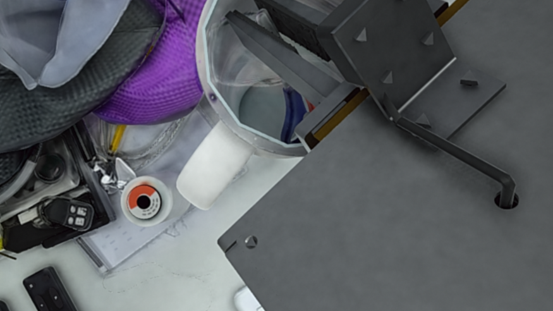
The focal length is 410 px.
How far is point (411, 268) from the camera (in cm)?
11.0
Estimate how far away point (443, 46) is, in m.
0.124
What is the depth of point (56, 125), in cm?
35.3
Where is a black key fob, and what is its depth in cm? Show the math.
Location: (54, 210)
Edge pixels: (39, 211), (93, 214)
Span in the image = sqrt((93 - 39)**2 + (214 - 211)**2) = 54 px
Actual span ~ 5.6 cm
Distance = focal length * actual span / span in the image = 410 * 5.6 / 54 = 42.5 cm
